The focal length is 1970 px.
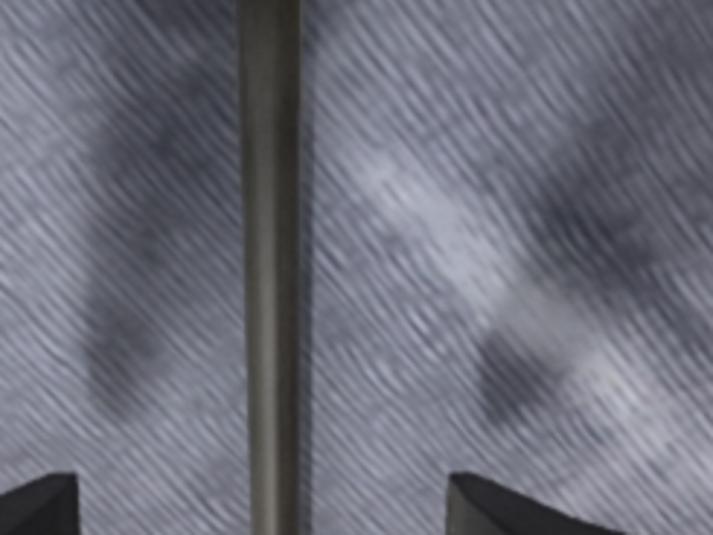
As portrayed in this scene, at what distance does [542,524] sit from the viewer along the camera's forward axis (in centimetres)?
15.4

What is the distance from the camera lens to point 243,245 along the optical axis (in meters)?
0.180

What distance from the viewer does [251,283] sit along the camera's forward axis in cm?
18.1

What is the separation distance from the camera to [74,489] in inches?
7.25

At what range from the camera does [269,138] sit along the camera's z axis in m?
0.170

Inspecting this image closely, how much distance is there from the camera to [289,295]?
0.182 meters

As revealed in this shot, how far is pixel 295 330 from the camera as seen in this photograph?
18.5 centimetres

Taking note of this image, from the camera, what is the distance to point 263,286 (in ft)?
0.592
